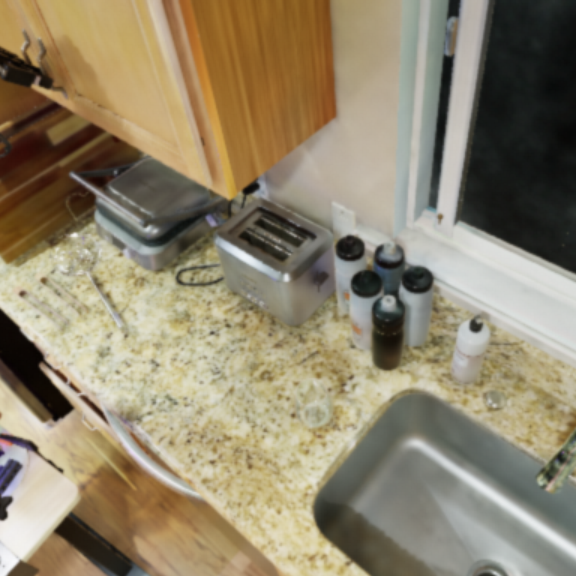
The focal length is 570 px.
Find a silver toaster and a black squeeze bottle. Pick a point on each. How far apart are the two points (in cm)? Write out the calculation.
Silver toaster: pixel (269, 237), depth ≈ 134.9 cm
Black squeeze bottle: pixel (390, 315), depth ≈ 115.5 cm
Difference in the image plane ≈ 31.4 cm
Depth difference = 134.9 - 115.5 = 19.4 cm
Straight-line distance = √(difference in the image plane² + depth difference²) = √(31.4² + 19.4²) = 36.9 cm
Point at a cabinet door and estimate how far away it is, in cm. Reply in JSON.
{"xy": [120, 60], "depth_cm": 92.7}
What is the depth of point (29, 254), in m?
1.664
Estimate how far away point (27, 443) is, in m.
1.255
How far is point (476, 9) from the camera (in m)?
0.875
